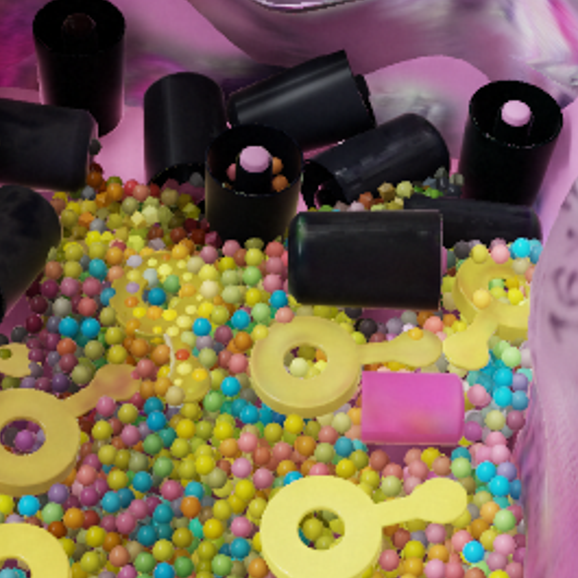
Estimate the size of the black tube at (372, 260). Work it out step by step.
Real span ≈ 4.7 cm
Opposite edges: (287, 260), (447, 260)
Apparent span = 447 − 287 = 160 px
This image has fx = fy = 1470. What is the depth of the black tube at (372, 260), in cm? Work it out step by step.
Distance from the camera = focal length × real span ÷ apparent span = 1470 × 4.7 ÷ 160 = 43.2 cm
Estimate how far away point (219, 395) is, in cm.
42.6
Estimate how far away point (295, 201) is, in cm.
46.1
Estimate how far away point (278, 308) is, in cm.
44.5
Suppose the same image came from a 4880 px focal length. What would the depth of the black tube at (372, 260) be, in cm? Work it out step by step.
Distance from the camera = focal length × real span ÷ apparent span = 4880 × 4.7 ÷ 160 = 143.3 cm
